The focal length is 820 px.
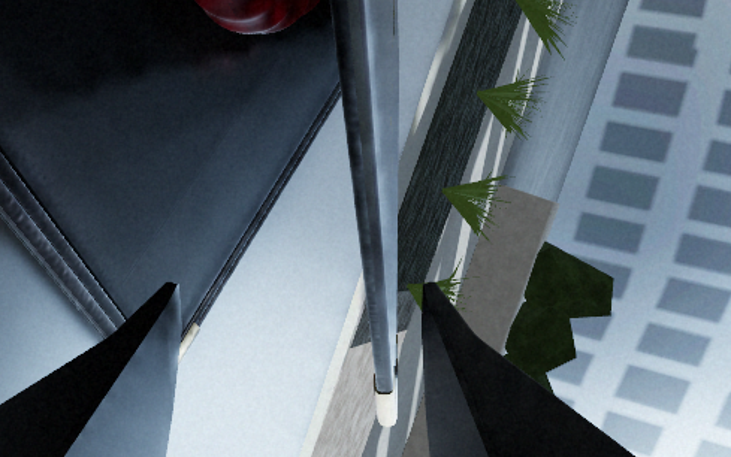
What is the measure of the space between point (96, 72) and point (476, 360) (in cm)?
9.9

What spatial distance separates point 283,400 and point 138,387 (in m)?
0.257

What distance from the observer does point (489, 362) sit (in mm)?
141

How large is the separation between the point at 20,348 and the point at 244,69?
3.85 inches

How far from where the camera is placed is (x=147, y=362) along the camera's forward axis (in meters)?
0.152

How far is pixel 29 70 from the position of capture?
0.503ft

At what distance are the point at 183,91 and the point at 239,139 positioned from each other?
0.135 feet

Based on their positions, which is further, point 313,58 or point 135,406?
point 313,58

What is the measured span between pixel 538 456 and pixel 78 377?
2.94 inches

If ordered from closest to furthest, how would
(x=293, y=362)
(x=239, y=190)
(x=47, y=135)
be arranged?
(x=47, y=135) < (x=239, y=190) < (x=293, y=362)

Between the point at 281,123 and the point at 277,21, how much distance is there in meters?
0.069

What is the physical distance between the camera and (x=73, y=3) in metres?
0.158

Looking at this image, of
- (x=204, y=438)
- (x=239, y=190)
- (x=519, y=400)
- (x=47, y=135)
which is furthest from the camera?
(x=204, y=438)

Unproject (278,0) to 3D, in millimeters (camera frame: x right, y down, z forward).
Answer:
(-21, -56, 202)

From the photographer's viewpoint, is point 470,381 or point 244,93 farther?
point 244,93

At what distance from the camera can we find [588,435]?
119 mm

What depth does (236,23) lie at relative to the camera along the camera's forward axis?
0.195m

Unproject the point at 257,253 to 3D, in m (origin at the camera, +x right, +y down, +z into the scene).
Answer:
(-0.040, 0.009, 0.302)

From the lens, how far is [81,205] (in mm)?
183

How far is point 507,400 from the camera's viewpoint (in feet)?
0.422

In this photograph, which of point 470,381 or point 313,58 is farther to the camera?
point 313,58

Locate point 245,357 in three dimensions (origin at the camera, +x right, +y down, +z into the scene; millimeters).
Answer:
(-48, 52, 328)

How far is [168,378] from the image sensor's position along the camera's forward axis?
0.546 feet
